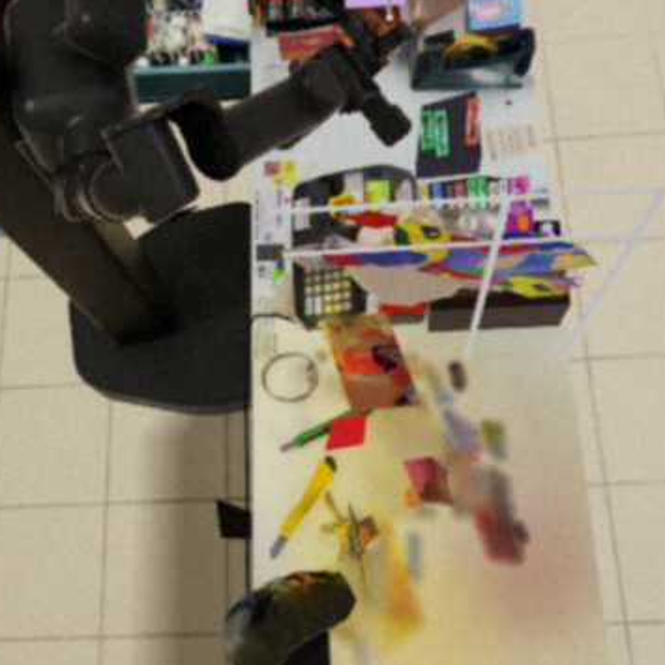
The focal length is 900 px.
the dark tape dispenser located at (454,60) distance from viewpoint: 1.6 meters
point (175,223) depth estimate: 2.5 meters
Distance (point (44,139), the dark tape dispenser located at (454,60)): 0.7 meters
point (83,364) camera distance: 2.4 meters
Distance (point (175,223), point (386,49)): 1.3 meters
depth margin point (83,375) over point (480,148): 0.9 meters
point (386,49) distance from viewpoint: 1.3 meters
